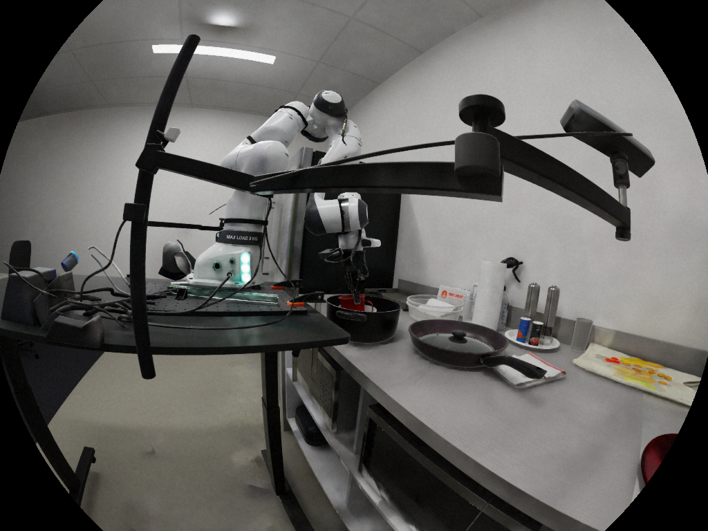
the white paper towel roll at pixel (487, 288) z-depth: 856 millimeters
the surface at (204, 436) z-depth: 1097 millimeters
the dark frying pan at pixel (497, 343) z-depth: 682 millimeters
the surface at (466, 69) z-depth: 1114 millimeters
the surface at (509, 122) z-depth: 938 millimeters
